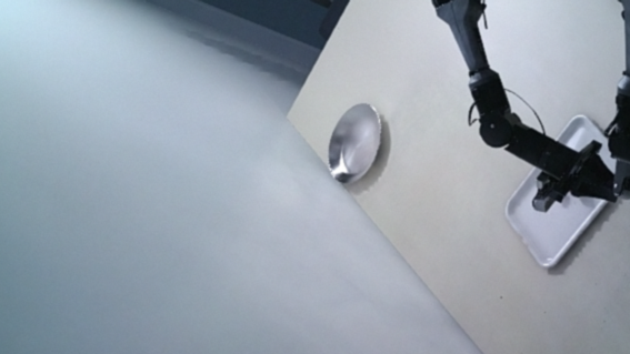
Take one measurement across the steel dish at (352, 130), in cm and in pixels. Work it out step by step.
Physical size ≈ 19.4 cm
Edge pixels: (341, 182), (367, 104)
Apparent size = √((367 - 341)² + (182 - 104)²) = 82 px
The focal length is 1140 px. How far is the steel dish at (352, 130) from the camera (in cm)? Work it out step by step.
Distance from the camera = focal length × physical size / apparent size = 1140 × 19.4 / 82 = 269.7 cm
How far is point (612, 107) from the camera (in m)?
2.127
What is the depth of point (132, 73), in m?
2.610
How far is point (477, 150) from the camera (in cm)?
238.1
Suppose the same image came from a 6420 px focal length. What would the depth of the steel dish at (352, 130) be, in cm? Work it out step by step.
Distance from the camera = focal length × physical size / apparent size = 6420 × 19.4 / 82 = 1518.9 cm
